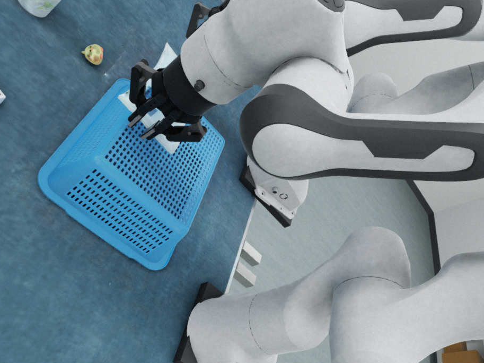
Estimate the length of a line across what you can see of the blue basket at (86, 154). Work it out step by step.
Physical size ≈ 26.0 cm
Opposite edges: (78, 125), (197, 209)
Size in pixels = sqrt((197 - 78)^2 + (209 - 125)^2) = 146 px
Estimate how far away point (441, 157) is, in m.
0.361
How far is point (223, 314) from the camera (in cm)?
69.1
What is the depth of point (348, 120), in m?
0.362
